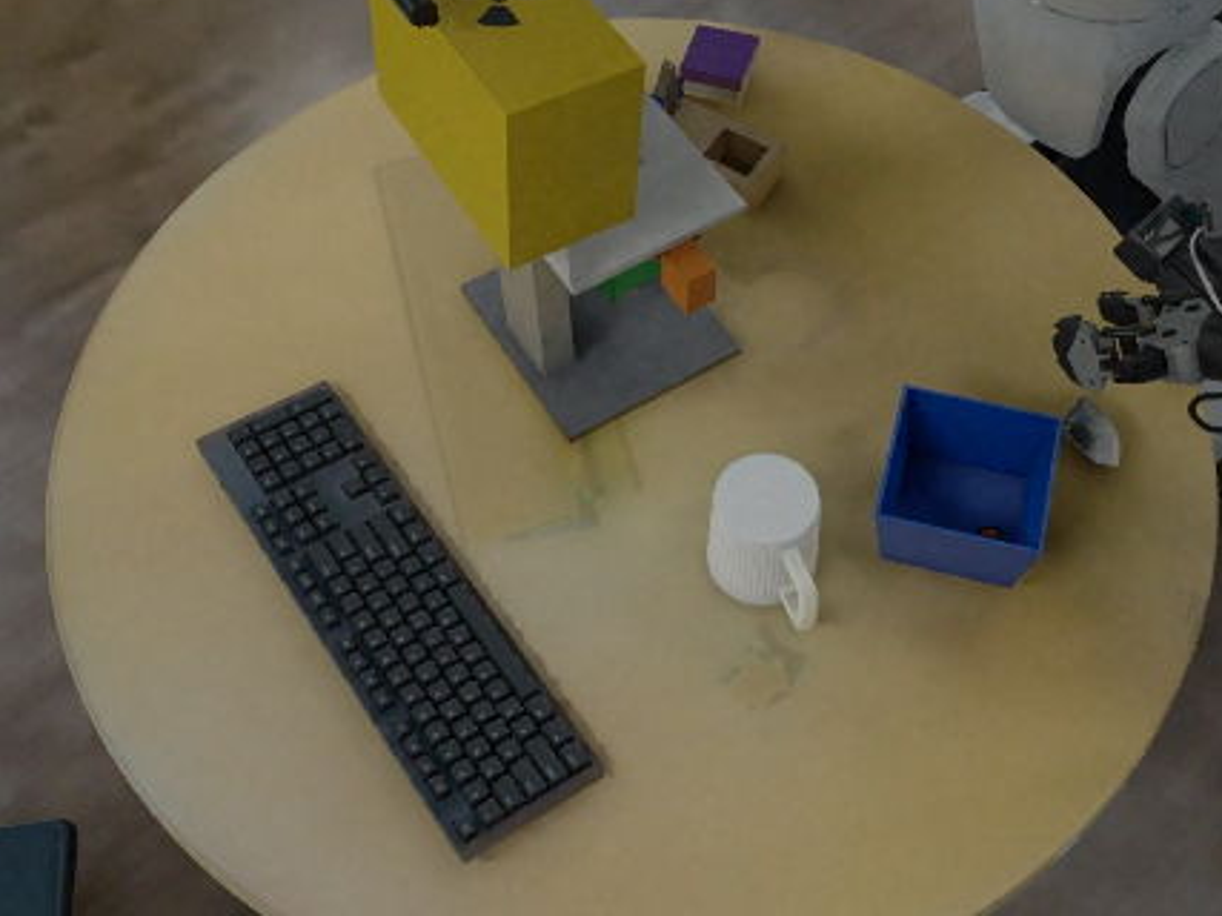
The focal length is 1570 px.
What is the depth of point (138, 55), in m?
2.732
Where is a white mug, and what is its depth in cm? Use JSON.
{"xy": [785, 513], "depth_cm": 120.5}
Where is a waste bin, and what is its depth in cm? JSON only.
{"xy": [968, 473], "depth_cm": 132.7}
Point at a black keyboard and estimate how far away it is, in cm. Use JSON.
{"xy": [336, 562], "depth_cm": 126.8}
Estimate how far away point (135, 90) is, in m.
2.683
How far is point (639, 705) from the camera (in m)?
1.220
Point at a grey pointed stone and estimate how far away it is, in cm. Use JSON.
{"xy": [1091, 425], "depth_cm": 132.3}
